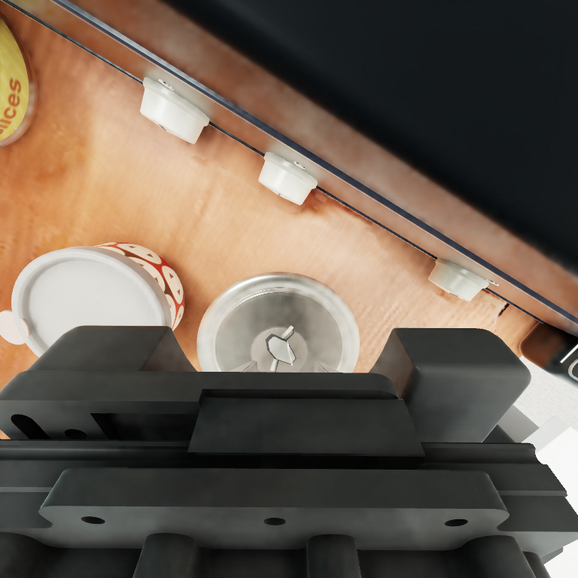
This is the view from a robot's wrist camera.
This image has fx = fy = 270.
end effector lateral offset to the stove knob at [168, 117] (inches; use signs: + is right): -1.8
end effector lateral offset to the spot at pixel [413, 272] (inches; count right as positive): +3.0
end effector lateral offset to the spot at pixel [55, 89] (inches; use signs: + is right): -4.2
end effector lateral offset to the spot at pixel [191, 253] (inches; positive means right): -2.1
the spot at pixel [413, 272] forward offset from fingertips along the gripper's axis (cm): 3.1
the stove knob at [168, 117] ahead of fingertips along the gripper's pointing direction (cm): 1.6
